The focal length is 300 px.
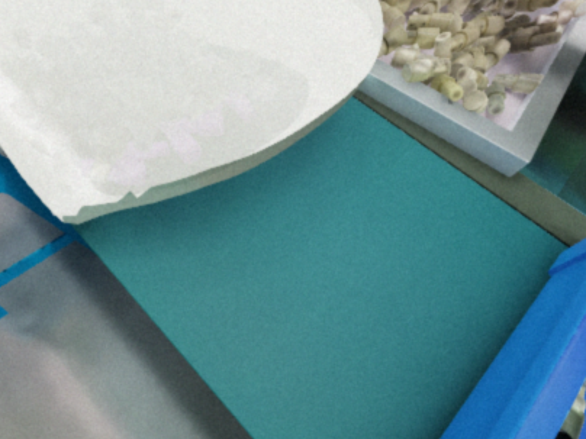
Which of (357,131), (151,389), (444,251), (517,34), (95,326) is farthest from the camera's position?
(95,326)

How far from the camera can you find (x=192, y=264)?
0.689 feet

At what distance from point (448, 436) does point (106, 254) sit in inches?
10.09

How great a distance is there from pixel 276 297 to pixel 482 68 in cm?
35.3

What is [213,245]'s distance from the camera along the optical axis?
0.730 ft

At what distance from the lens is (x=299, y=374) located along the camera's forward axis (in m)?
0.186

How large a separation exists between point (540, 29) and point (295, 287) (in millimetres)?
471

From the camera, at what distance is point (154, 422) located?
67.8 cm

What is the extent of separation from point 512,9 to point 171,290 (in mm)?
545

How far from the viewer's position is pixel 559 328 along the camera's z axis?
170 mm

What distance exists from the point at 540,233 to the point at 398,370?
0.200 m

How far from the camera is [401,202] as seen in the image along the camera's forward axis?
28.9cm

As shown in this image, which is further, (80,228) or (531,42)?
(531,42)

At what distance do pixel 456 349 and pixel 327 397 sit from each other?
0.105 meters

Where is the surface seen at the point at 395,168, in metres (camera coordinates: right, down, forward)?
(0.093, -0.044, 0.311)

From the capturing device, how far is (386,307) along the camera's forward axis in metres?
0.228

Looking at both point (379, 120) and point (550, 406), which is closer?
point (550, 406)

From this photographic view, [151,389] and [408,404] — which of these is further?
[151,389]

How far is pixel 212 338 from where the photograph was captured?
185 millimetres

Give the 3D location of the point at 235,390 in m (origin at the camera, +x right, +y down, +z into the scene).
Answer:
(-0.038, 0.110, 0.171)

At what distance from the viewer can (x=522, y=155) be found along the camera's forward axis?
12.69 inches

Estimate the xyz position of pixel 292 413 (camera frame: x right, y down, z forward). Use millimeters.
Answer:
(-2, 124, 173)

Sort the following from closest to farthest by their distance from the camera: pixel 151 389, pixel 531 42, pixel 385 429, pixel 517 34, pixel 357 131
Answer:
pixel 385 429 < pixel 357 131 < pixel 531 42 < pixel 517 34 < pixel 151 389
